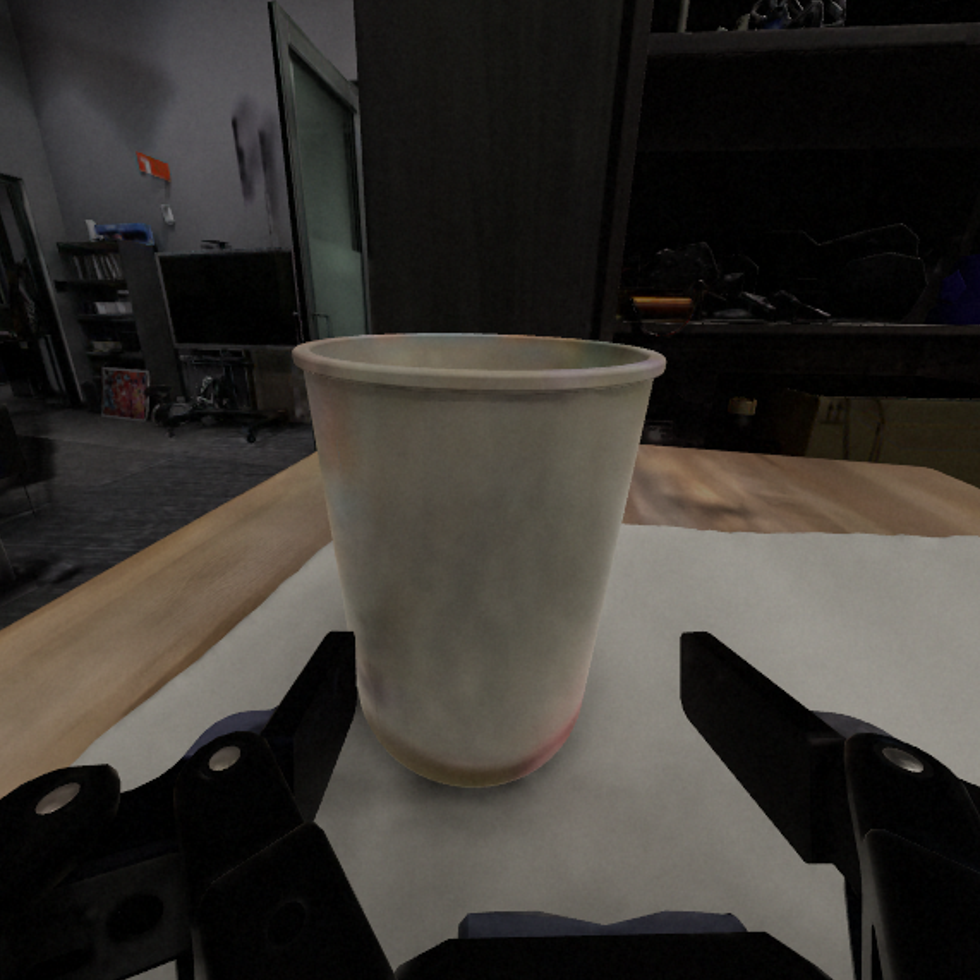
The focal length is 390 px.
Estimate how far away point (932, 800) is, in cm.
5.0
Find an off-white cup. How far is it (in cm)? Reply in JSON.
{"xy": [435, 515], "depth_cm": 7.8}
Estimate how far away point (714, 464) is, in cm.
37.5
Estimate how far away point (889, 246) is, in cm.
71.0
